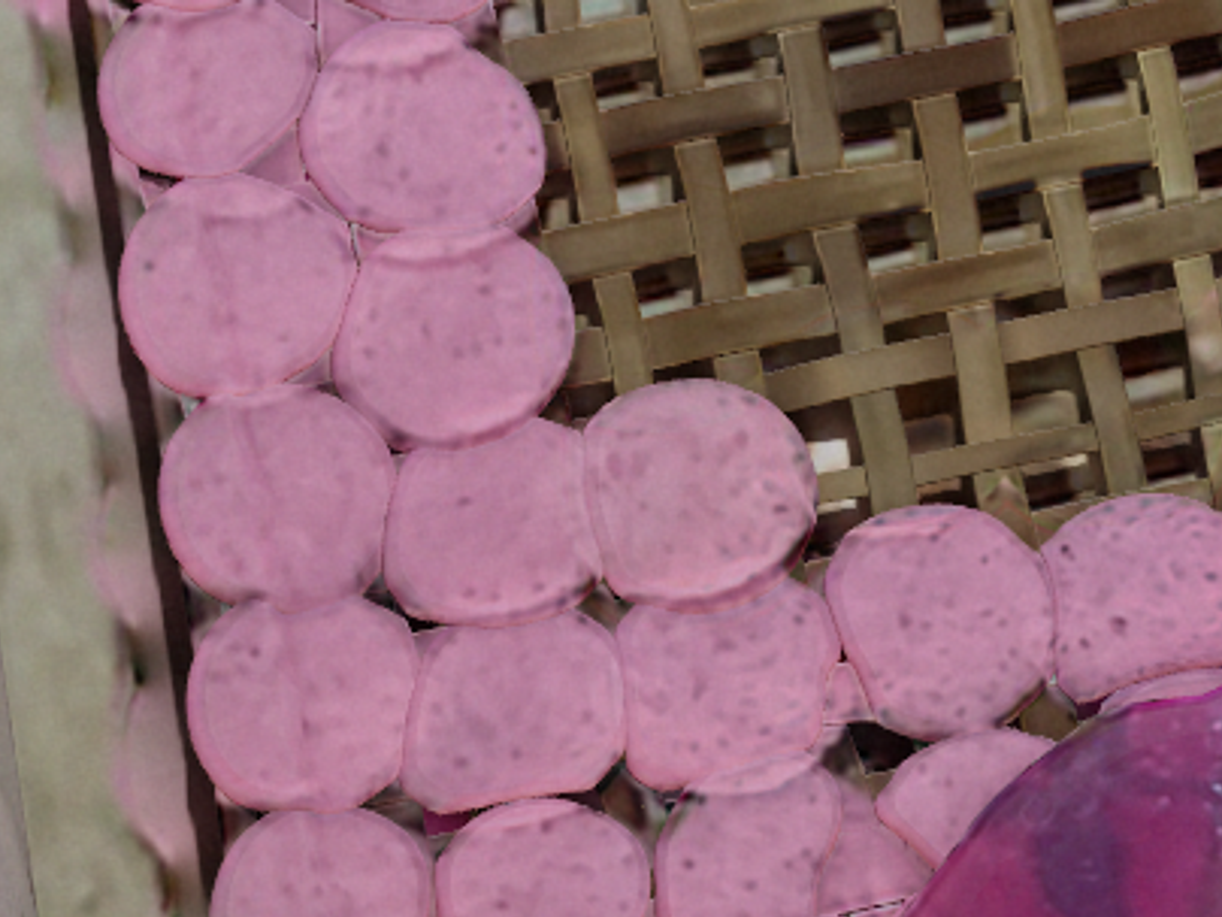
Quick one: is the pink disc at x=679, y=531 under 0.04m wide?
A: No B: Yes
A
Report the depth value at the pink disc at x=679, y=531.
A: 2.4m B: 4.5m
A
